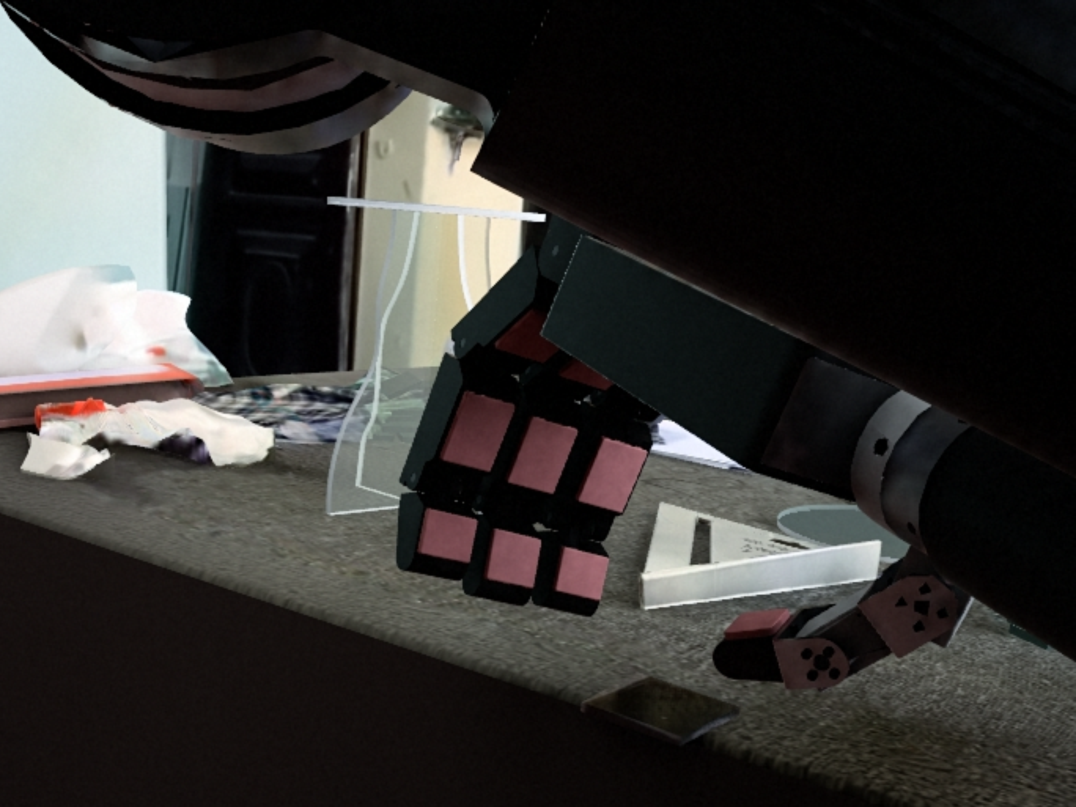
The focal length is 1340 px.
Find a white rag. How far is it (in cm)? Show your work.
Position in the image: (148, 428)
Endpoints: (75, 414), (275, 444)
Span in pixels = sqrt((275 - 75)^2 + (444 - 414)^2) = 202 px
Physical span: about 16.3 cm
Distance = focal length * physical span / span in pixels = 1340 * 16.3 / 202 = 108.1 cm
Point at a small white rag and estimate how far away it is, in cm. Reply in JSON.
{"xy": [88, 463], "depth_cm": 92.8}
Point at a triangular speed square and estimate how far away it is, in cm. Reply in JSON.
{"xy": [749, 574], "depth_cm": 76.8}
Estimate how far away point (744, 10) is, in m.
0.184
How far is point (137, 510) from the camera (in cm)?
85.2
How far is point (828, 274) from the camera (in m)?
0.203
